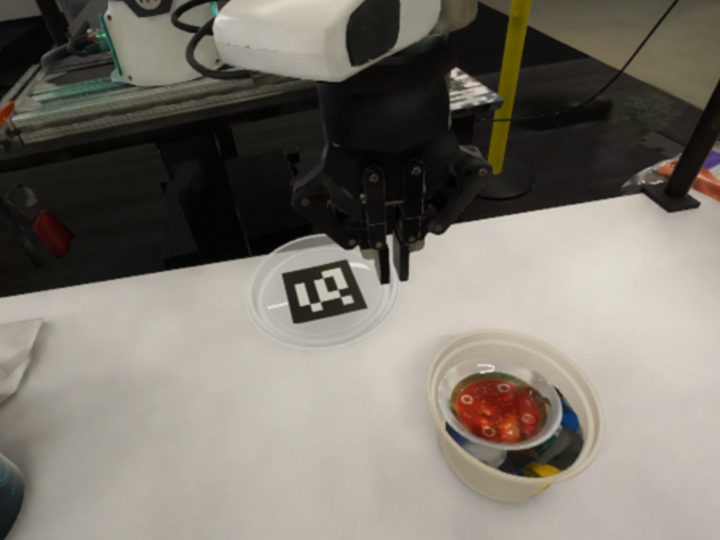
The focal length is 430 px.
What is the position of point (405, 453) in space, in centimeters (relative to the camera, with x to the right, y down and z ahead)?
(3.5, 14.7, 37.0)

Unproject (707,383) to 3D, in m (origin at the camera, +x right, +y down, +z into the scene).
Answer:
(0.291, 0.093, 0.406)

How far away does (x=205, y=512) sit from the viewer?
1.118 feet

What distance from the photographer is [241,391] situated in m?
0.41

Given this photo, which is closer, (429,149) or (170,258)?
(429,149)

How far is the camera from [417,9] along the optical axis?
16.9 cm

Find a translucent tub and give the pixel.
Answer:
(456, 349)

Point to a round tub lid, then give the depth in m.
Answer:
(307, 306), 0.321 m

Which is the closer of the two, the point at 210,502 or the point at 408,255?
the point at 408,255

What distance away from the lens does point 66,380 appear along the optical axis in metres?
0.43

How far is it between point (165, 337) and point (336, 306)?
9.67 inches

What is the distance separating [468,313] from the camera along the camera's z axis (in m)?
0.47

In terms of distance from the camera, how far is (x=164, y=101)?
0.55 meters

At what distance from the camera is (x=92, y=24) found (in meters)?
1.03

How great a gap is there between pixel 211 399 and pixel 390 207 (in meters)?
0.74

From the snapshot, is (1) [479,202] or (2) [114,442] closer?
(2) [114,442]

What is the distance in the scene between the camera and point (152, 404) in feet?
1.33

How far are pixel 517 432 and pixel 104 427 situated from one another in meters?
0.35

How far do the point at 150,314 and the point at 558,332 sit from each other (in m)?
0.44
